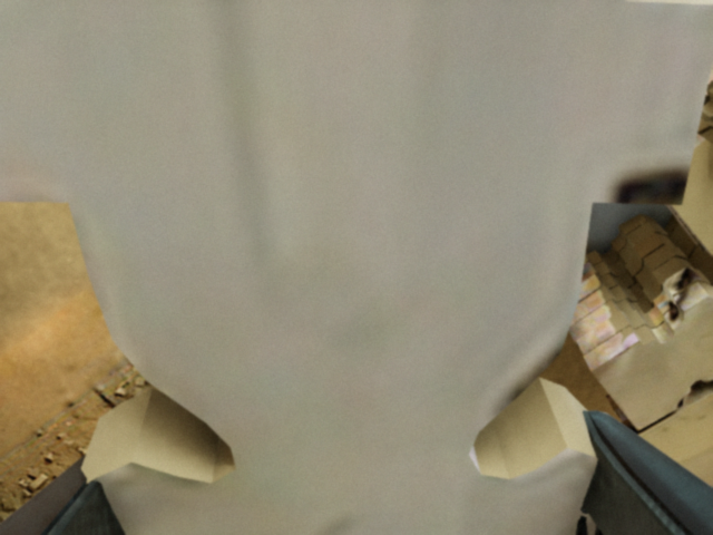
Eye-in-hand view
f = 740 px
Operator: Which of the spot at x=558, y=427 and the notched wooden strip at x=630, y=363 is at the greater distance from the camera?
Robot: The notched wooden strip at x=630, y=363.
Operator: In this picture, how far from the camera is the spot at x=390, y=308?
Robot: 7.2 cm.
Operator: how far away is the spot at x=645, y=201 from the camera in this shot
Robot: 6.7 cm.
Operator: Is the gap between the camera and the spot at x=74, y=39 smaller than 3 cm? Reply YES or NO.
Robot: NO.
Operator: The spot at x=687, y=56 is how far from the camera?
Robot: 6.0 cm.
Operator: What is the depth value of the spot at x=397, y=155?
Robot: 6.3 cm.
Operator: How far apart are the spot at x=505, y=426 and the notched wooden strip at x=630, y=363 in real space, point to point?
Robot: 33.0 cm.
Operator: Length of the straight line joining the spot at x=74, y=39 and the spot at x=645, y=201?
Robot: 5.0 cm.
